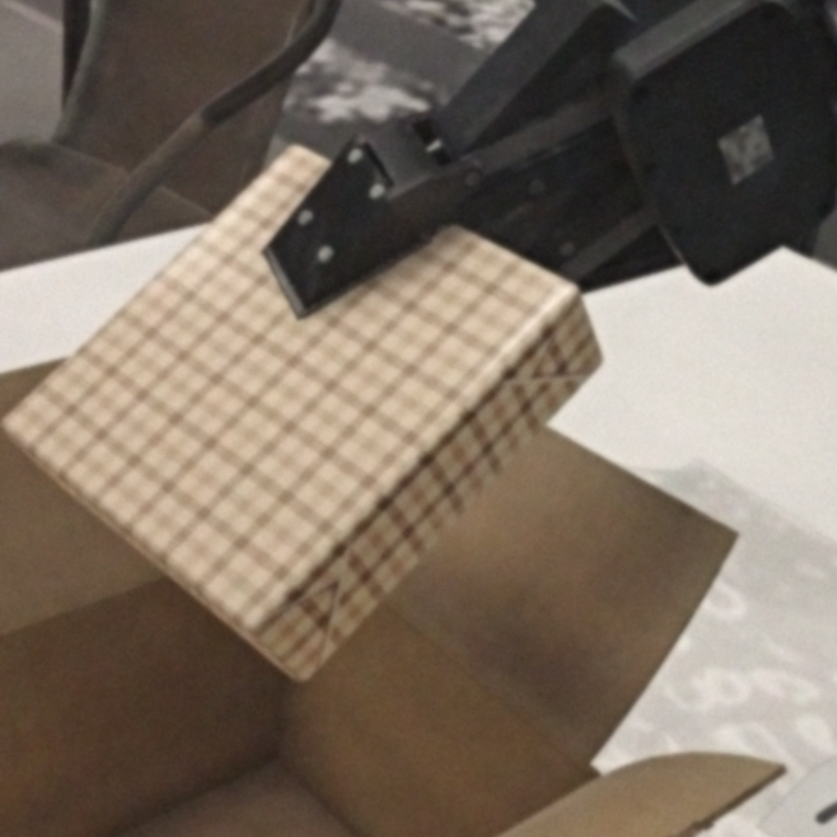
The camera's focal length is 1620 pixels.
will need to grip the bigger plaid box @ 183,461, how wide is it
10.4 centimeters
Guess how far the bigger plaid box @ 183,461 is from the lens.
36.6 centimeters
